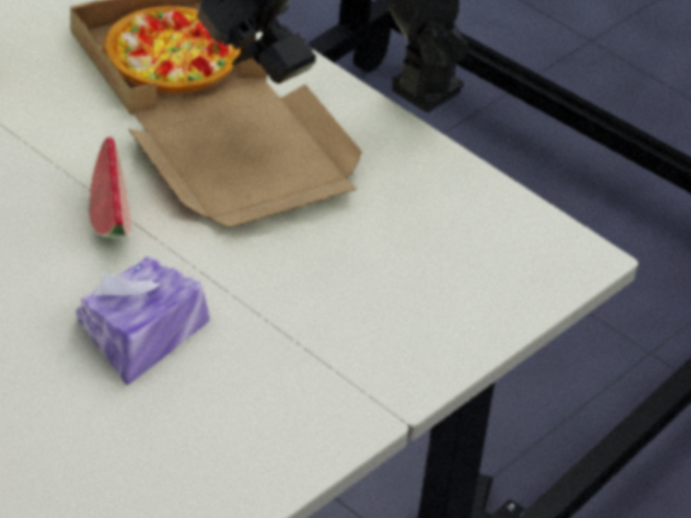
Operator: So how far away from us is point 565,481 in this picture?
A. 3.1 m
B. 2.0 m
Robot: A.
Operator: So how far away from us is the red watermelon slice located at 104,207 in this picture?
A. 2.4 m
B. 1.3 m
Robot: A.
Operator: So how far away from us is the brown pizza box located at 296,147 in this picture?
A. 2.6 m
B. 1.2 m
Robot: A.
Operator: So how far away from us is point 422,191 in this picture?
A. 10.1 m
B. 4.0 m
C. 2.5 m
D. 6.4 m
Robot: C.
